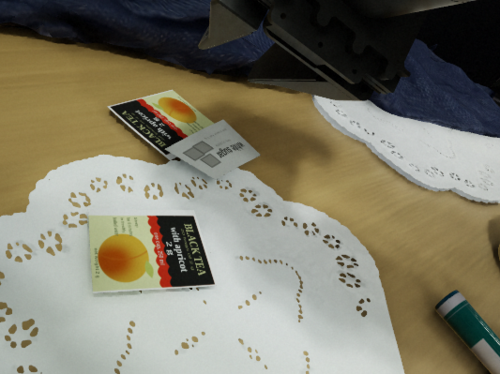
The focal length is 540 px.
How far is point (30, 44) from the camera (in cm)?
37.6
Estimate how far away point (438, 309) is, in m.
0.35
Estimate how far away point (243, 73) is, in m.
0.45
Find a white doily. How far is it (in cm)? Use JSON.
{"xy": [473, 144], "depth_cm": 58.6}
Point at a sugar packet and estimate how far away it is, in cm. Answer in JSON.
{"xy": [205, 144], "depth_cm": 36.6}
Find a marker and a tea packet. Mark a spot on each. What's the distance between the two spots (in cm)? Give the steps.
Marker: pixel (496, 358), depth ≈ 32.6 cm
Tea packet: pixel (133, 261), depth ≈ 27.3 cm
Difference in the image plane ≈ 21.4 cm
Depth difference = 32.6 - 27.3 = 5.3 cm
Total distance = √(difference in the image plane² + depth difference²) = √(21.4² + 5.3²) = 22.0 cm
